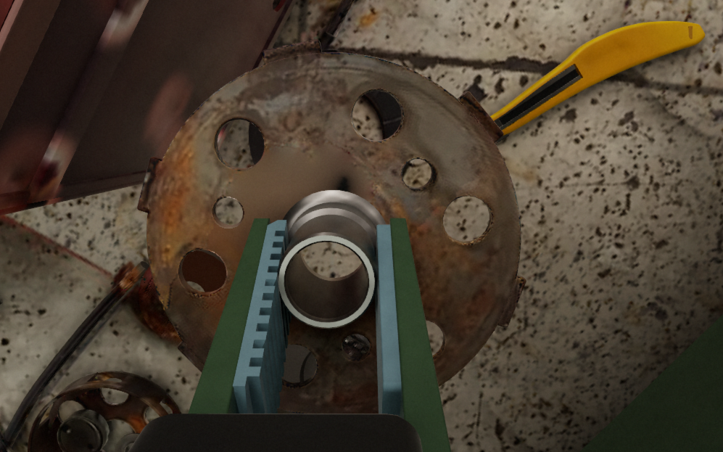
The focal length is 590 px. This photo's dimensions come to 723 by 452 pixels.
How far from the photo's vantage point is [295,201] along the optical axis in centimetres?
14.6

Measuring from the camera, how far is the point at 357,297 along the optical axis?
126 mm

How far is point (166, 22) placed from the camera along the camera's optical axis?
0.689 ft

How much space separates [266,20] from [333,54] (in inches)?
8.86

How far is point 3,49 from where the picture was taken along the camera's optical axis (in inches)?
5.14

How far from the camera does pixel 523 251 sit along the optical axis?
40.7 cm

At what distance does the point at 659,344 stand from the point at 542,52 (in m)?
0.219

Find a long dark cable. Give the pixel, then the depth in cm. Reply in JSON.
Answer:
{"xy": [120, 289], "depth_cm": 40.1}

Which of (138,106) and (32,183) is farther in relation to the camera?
(138,106)

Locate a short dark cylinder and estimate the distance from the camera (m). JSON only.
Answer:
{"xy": [76, 443], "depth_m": 0.414}

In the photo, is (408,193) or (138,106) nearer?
(408,193)

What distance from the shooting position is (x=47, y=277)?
409mm

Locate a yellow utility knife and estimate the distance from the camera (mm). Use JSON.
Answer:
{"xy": [585, 70], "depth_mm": 379}

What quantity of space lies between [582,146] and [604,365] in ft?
0.509

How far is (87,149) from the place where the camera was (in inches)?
8.00

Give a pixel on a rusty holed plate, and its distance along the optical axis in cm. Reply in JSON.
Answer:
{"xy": [303, 125], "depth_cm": 14.2}

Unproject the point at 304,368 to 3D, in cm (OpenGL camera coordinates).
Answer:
(-4.0, -9.8, -41.1)

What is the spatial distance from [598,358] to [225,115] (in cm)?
36.2

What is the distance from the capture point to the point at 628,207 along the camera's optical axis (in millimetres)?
403

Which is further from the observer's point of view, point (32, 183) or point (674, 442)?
point (674, 442)

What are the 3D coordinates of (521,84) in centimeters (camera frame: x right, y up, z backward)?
(10.5, 9.3, -39.0)
